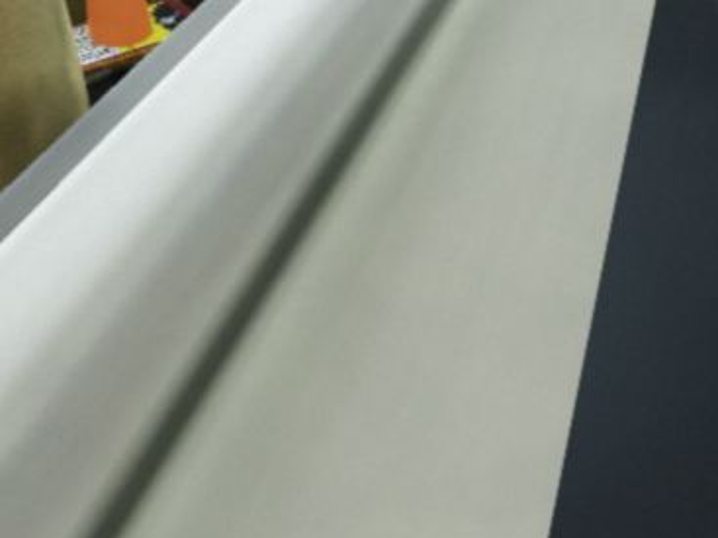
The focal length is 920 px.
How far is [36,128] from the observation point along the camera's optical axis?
15.54 inches

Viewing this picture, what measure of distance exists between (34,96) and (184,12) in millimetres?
771

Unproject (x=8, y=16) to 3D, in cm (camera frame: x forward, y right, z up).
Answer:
(35.4, -13.9, 10.0)

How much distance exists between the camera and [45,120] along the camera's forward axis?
0.398 meters

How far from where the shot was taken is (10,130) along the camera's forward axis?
386 mm

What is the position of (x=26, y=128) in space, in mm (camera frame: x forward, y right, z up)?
(391, -145, 61)

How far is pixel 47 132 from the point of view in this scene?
1.318 feet

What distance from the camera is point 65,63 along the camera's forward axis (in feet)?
1.306

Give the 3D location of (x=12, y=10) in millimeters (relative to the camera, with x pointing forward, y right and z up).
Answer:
(355, -137, 102)

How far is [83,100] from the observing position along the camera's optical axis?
42.2 cm

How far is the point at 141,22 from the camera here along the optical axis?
1.044m

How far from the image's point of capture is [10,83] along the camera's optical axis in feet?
1.221

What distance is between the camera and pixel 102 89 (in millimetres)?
1027

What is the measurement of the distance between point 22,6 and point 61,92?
5.0 centimetres
